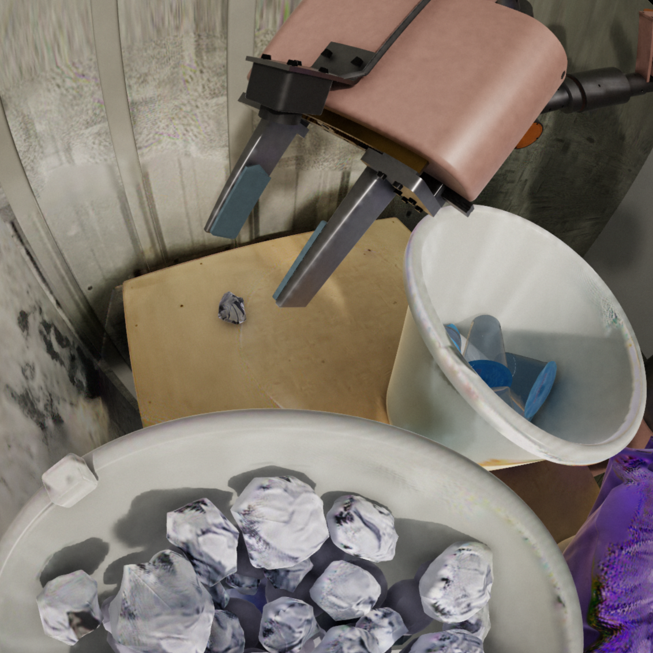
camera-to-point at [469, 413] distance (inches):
8.7
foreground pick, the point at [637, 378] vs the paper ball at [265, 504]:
paper ball at [265, 504]
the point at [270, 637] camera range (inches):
4.1
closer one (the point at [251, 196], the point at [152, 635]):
point at [152, 635]
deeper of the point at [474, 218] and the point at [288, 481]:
point at [474, 218]
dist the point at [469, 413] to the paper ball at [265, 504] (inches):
6.3
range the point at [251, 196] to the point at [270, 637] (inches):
9.1
